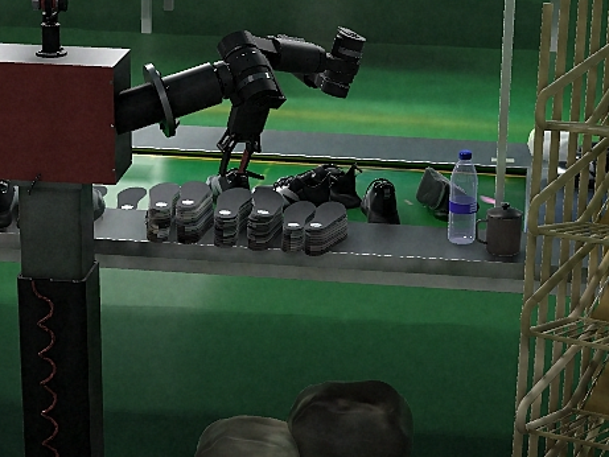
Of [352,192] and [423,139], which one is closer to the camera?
[352,192]

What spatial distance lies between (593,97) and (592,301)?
1.574 feet

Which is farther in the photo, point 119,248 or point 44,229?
point 119,248

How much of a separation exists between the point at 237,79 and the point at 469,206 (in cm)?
75.3

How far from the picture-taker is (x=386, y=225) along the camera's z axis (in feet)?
14.836

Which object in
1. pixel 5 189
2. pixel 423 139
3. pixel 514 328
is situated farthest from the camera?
pixel 514 328

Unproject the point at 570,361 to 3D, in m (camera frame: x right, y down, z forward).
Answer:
(0.537, 0.269, 3.615)

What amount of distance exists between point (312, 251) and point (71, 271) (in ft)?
2.048

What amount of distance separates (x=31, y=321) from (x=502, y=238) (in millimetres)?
1142

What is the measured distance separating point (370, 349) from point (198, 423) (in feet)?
2.484

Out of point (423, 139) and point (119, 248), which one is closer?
point (119, 248)

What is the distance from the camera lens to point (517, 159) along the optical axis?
5.092 m

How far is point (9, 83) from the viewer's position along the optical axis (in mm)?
3842

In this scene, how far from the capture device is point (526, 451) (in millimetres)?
4941

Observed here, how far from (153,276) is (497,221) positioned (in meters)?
2.150

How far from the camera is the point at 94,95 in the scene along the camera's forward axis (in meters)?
3.826

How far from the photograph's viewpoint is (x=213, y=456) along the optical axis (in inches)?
174.73

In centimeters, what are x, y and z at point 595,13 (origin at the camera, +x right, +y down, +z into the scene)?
(56.5, -41.7, 348.3)

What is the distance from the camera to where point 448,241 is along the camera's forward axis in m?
4.415

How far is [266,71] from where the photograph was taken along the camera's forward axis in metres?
3.916

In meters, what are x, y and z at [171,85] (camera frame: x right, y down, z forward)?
(-0.289, -0.311, 3.879)

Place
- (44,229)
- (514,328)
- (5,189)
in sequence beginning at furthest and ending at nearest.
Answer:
(514,328) → (5,189) → (44,229)

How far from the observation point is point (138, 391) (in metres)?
5.276
